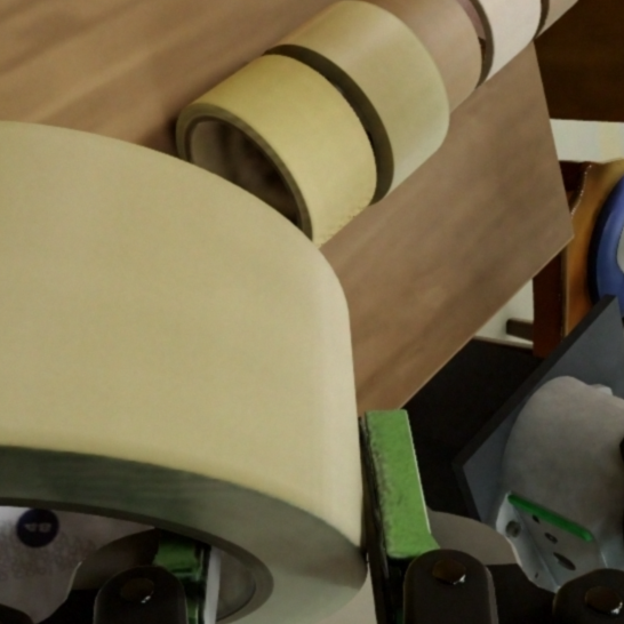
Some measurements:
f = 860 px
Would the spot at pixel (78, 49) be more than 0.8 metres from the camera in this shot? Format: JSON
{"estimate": false}

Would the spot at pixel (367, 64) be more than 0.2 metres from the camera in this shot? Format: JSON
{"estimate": true}

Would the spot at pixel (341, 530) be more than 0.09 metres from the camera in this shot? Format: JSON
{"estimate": true}

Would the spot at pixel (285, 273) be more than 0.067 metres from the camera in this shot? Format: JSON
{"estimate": true}

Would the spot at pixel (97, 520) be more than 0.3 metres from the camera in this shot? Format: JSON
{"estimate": false}

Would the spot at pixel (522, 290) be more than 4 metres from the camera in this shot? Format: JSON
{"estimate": false}

